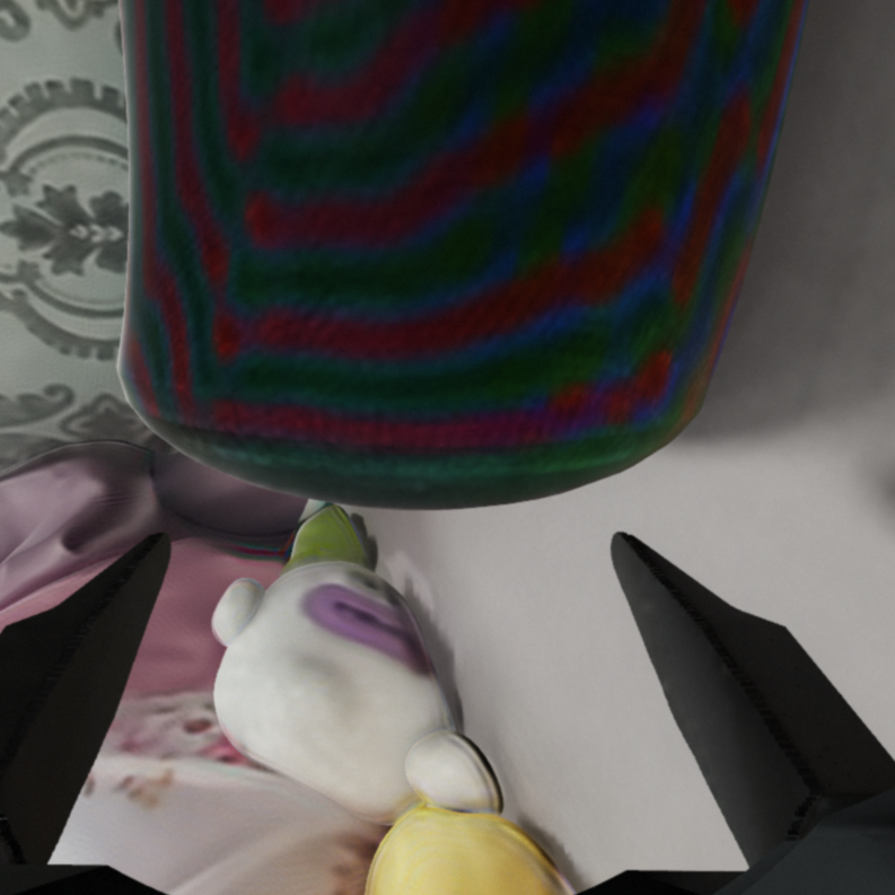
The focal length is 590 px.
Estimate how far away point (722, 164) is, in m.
0.11
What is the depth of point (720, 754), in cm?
8.7
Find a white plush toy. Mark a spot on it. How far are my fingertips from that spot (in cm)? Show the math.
Where the fingertips would meet: at (390, 515), depth ≈ 13.6 cm
White plush toy: at (354, 718), depth ≈ 30.5 cm
Ahead = object depth - fingertip depth = 30.5 - 13.6 = 16.9 cm
Right of the fingertips ≈ -1.5 cm
Down from the fingertips ≈ 13.6 cm
Total distance = sqrt(ahead^2 + right^2 + down^2) = sqrt(16.9^2 + (-1.5)^2 + 13.6^2) = 21.7 cm
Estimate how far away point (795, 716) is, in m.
0.08
